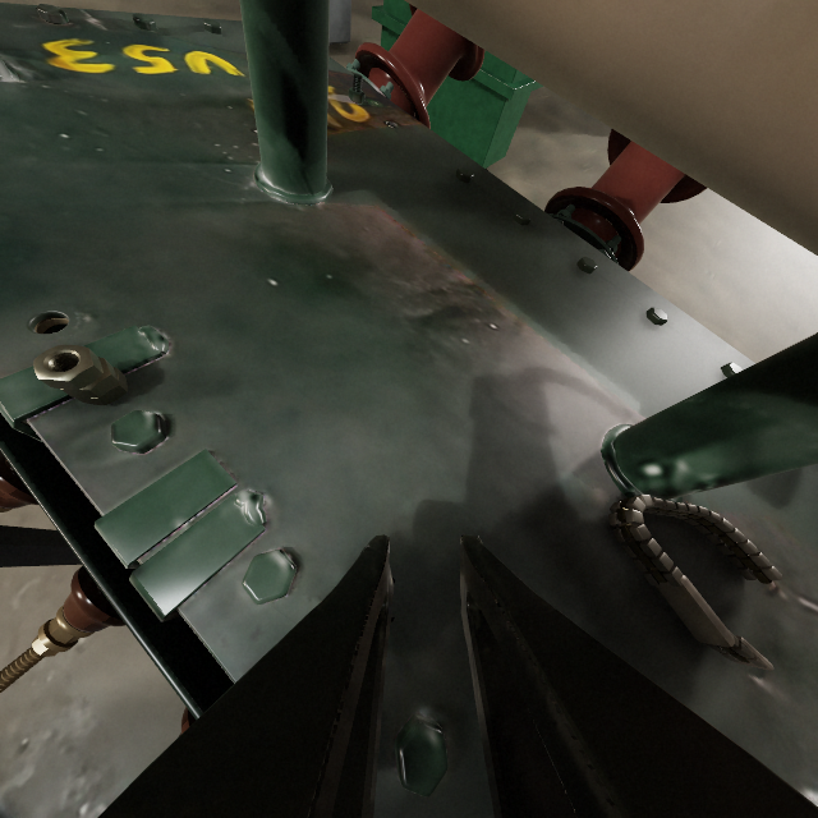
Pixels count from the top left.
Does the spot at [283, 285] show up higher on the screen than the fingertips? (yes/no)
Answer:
Yes
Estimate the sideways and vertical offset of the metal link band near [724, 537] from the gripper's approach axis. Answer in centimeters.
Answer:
right 16 and down 5
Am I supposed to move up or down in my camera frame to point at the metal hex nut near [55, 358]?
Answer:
up
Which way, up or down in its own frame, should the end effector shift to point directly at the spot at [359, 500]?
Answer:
down
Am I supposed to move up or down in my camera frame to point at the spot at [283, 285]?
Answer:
up
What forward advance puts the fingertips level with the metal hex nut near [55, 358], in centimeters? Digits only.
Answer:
4
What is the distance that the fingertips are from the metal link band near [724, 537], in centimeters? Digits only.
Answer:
18
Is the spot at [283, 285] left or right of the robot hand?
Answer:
left
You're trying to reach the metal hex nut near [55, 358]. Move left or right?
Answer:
left
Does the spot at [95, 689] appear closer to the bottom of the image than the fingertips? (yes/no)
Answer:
Yes
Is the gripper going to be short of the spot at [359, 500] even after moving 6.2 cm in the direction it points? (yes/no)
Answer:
No
